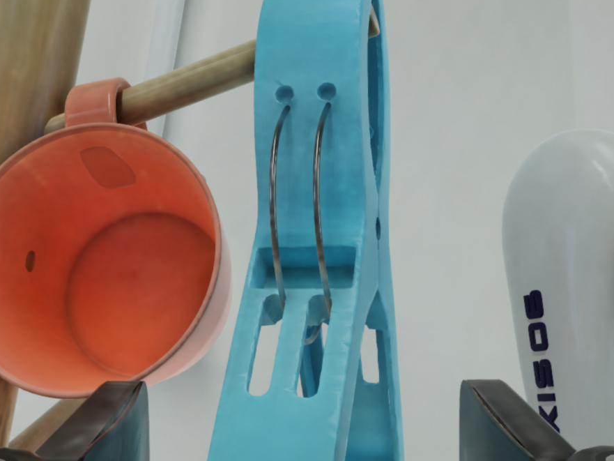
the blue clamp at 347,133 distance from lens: 0.149 m.
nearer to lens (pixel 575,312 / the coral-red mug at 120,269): The coral-red mug at 120,269.
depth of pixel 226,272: 0.165 m.
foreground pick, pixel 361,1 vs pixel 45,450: Pixel 45,450.
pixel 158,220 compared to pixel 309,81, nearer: Pixel 309,81.
